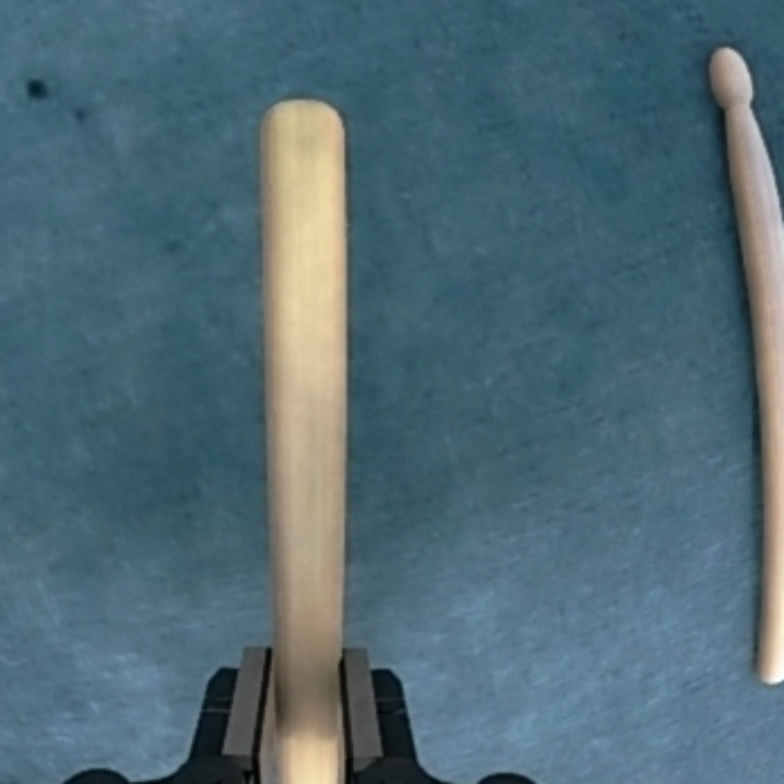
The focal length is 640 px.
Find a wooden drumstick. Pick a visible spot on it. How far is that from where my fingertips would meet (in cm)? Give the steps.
Where the fingertips would meet: at (305, 696), depth ≈ 12.5 cm
Wooden drumstick: at (295, 447), depth ≈ 11.2 cm
Ahead = object depth − fingertip depth = 11.2 − 12.5 = -1.3 cm
Right of the fingertips ≈ -0.1 cm
Down from the fingertips ≈ -6.1 cm
Straight-line distance = √(ahead² + right² + down²) = √((-1.3)² + (-0.1)² + (-6.1)²) = 6.2 cm
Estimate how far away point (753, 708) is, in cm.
19.3
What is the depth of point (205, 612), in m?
0.184
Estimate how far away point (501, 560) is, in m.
0.182
